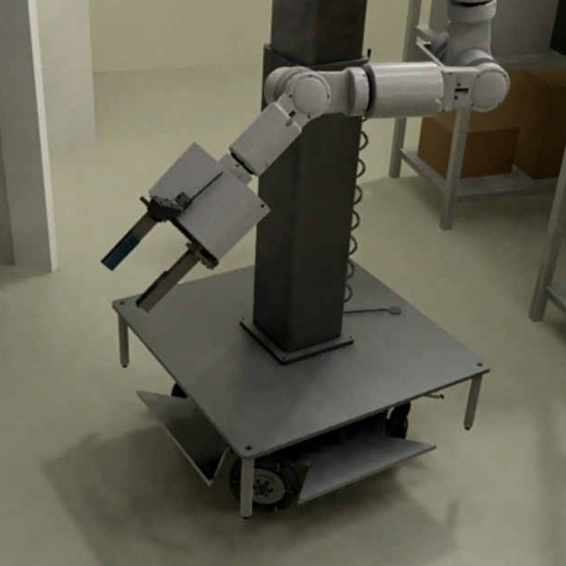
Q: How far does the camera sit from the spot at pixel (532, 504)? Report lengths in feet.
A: 6.5ft
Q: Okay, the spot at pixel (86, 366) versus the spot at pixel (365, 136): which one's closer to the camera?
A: The spot at pixel (365, 136)
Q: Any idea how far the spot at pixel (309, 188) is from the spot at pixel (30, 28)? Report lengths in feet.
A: 3.3ft
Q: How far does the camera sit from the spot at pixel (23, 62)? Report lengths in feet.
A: 7.9ft
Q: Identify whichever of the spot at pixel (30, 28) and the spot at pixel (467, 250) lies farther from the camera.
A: The spot at pixel (467, 250)
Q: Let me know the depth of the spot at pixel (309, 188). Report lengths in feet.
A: 5.7ft
